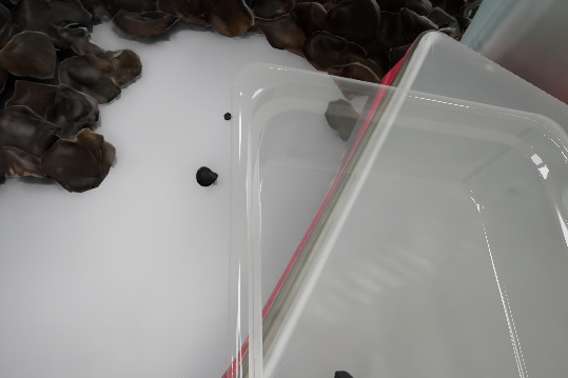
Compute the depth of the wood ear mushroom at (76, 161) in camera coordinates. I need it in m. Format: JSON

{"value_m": 0.249}

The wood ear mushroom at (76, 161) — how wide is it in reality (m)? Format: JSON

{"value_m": 0.039}

